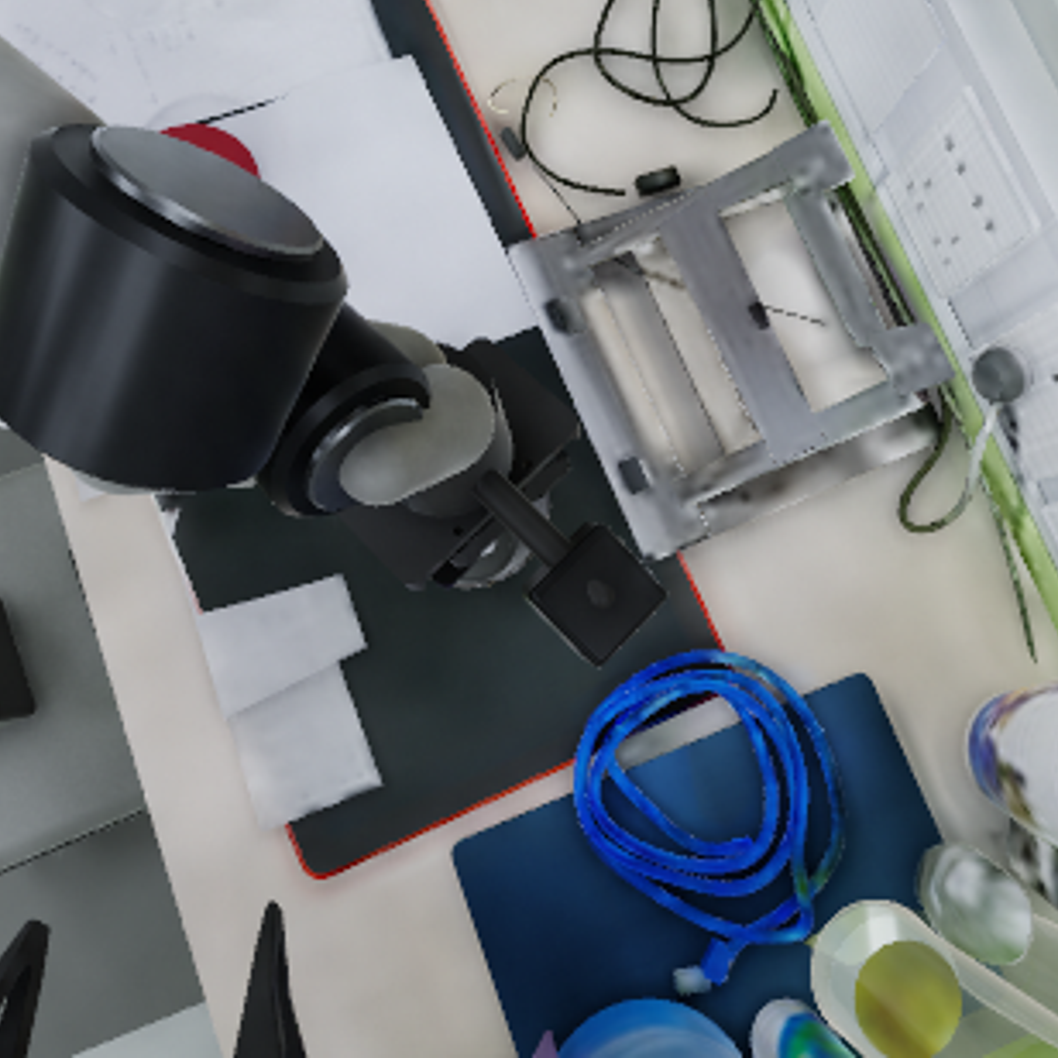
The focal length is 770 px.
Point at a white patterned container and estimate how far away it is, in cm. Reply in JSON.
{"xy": [1018, 784], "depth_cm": 42.5}
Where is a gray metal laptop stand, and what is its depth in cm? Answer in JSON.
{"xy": [778, 455], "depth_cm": 48.4}
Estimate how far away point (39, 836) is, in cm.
93.0
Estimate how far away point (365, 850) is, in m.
0.453
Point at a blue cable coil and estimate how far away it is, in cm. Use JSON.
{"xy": [609, 853], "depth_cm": 45.4}
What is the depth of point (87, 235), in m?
0.137
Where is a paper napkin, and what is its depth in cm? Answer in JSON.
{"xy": [310, 757], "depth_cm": 45.7}
